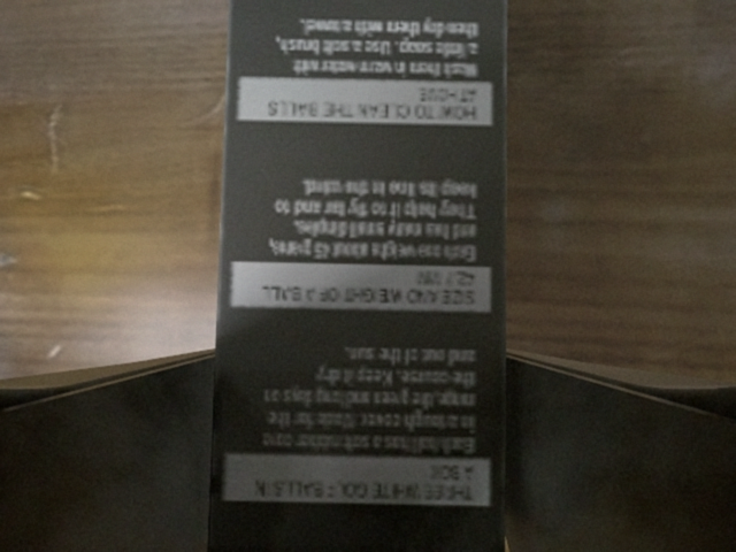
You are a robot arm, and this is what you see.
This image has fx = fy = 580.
**Hey, which is nearer the camera, the spot at pixel <407, 62> or the spot at pixel <733, 114>? Reply in plain English.**
Pretty sure it's the spot at pixel <407, 62>.

**Estimate how far from the lens the spot at pixel <351, 55> is. Reply in plain English.**
The camera is 0.089 metres from the spot at pixel <351, 55>.

**Check whether the distance from the camera to the spot at pixel <469, 351> exceeds 0.2 metres.**
No

**Report the depth value at the spot at pixel <352, 547>. Reply in plain English.**
0.084 metres, roughly.

**how far away is the spot at pixel <205, 541> from the camera in this shot
Reply in plain English.**
0.089 metres, roughly.

**Find the distance between the spot at pixel <489, 219> and the camera. Reply in plain English.**
I'd estimate 0.087 metres.

